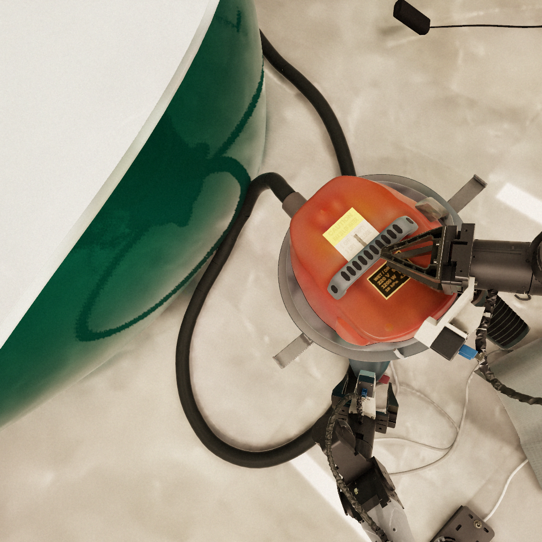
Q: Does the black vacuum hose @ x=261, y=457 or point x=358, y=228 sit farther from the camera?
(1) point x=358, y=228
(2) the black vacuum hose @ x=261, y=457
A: 2
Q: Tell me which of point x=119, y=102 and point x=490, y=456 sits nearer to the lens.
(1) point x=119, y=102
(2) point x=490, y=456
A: 2
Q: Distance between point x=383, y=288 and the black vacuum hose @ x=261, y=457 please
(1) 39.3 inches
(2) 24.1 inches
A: 2
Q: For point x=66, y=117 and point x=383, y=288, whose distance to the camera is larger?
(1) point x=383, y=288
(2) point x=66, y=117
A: 2
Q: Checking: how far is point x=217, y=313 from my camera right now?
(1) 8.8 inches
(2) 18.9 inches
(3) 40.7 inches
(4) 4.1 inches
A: 3
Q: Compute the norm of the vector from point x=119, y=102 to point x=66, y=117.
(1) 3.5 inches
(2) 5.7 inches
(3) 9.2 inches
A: 2
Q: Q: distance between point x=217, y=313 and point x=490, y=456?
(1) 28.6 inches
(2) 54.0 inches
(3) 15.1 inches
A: 1
